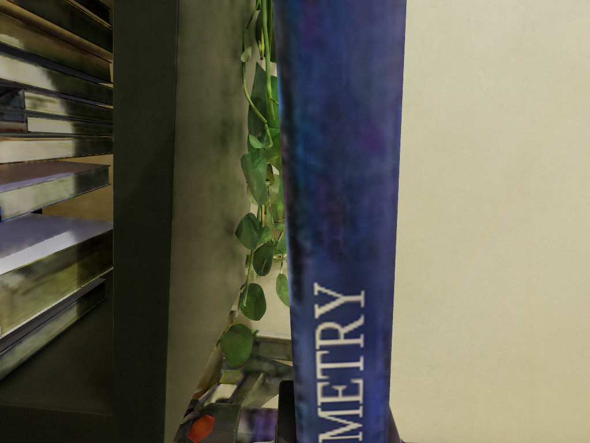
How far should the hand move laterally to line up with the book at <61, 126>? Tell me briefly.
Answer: Looks like 9.0in left.
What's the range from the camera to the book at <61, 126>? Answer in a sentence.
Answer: It's 12.4in away.
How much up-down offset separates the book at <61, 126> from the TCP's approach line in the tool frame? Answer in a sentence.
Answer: The book at <61, 126> is 4.3in up.
